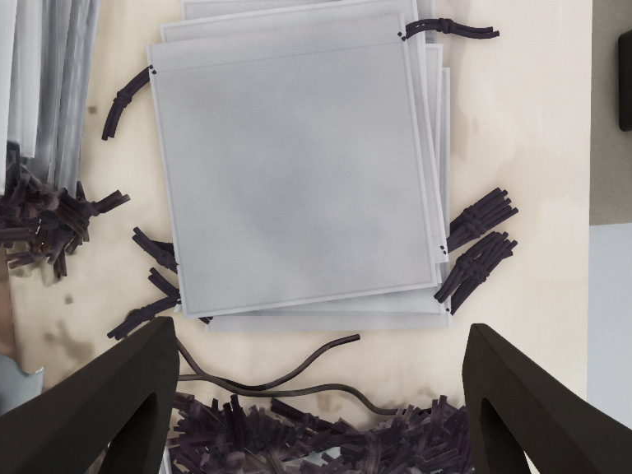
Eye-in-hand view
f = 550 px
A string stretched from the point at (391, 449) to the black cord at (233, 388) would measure 4.7 inches.
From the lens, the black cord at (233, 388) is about 14.6 inches away.
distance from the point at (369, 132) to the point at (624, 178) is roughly 29.2 inches
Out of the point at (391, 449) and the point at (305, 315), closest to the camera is the point at (391, 449).
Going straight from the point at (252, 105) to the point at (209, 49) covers 1.7 inches.
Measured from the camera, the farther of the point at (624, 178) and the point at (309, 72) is the point at (624, 178).
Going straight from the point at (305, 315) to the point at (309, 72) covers 6.1 inches.
